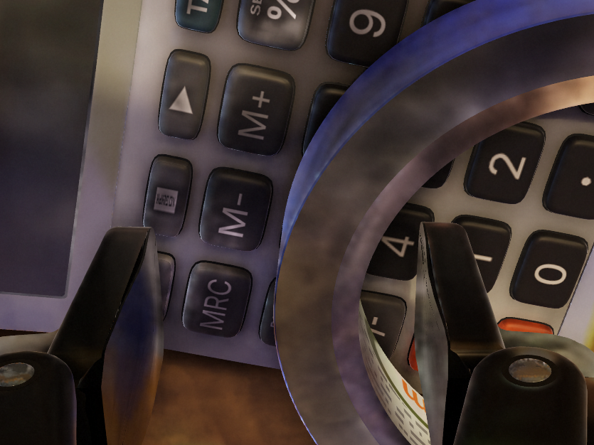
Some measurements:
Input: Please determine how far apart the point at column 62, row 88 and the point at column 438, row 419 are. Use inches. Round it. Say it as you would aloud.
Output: Three inches
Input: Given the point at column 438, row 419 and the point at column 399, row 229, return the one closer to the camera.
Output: The point at column 438, row 419
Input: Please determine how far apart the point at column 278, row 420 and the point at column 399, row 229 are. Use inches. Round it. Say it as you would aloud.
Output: Two inches
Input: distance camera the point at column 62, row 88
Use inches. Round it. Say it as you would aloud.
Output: Six inches
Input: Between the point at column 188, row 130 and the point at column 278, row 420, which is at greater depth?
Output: The point at column 278, row 420
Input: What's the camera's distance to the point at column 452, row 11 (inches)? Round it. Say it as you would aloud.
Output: Six inches
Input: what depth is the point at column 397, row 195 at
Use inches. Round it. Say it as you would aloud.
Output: Five inches
